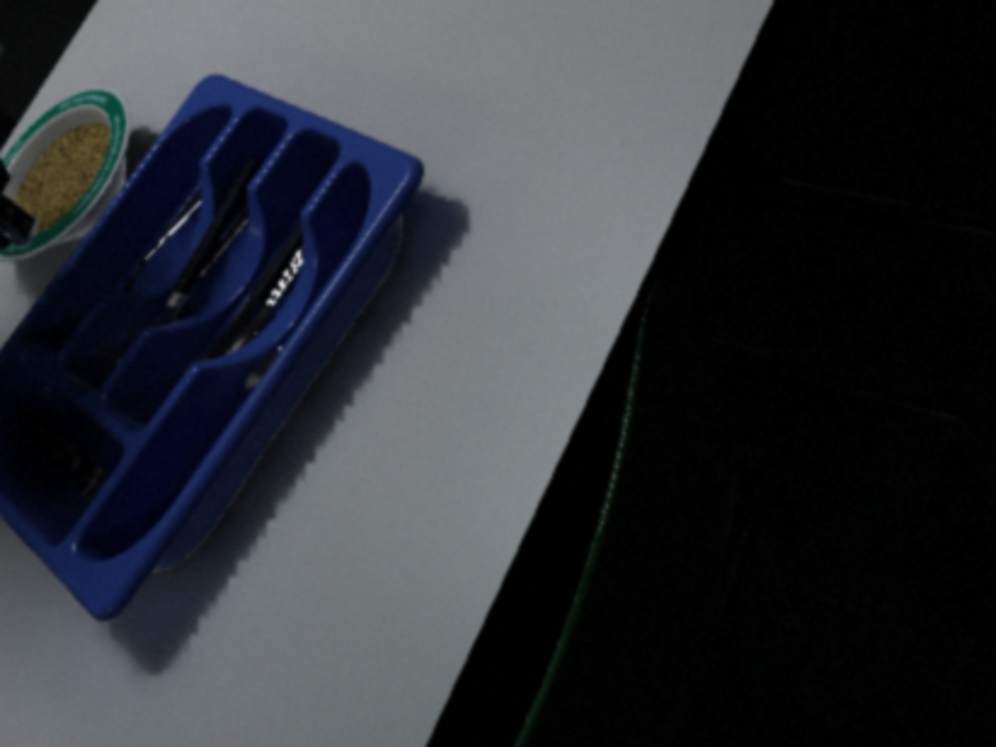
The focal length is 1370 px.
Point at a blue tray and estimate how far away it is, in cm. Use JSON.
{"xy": [185, 403], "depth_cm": 89.3}
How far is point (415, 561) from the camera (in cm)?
78.1
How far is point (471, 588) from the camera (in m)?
0.751
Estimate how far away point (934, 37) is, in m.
1.713
